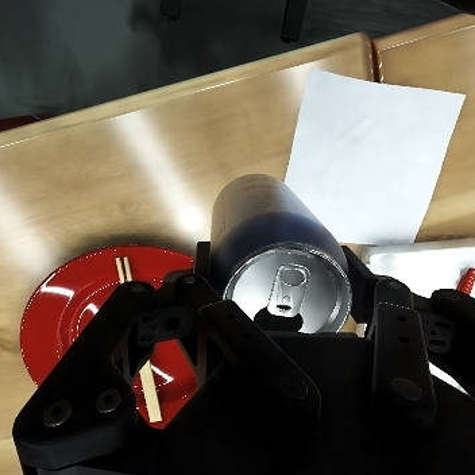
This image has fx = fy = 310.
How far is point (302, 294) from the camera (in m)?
0.127
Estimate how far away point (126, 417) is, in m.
0.064
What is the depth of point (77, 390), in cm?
6.8
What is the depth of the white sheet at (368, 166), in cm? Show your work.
Actual span ≈ 16.5 cm
Edge pixels: (352, 242), (386, 83)
Span in pixels = √((386 - 352)² + (242 - 83)²) = 163 px
Depth = focal length × actual span / span in pixels = 310 × 16.5 / 163 = 31.4 cm
